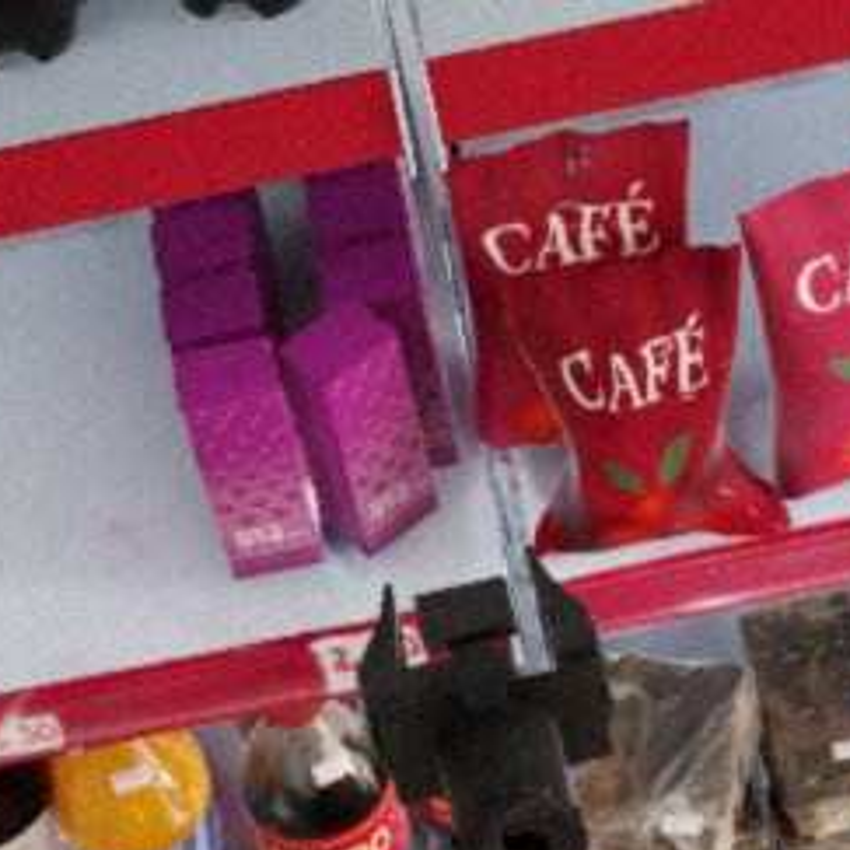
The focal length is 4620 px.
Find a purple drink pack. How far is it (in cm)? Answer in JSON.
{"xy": [362, 491], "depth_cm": 227.3}
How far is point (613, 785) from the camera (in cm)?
248.9
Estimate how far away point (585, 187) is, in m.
2.233
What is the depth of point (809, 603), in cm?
254.3
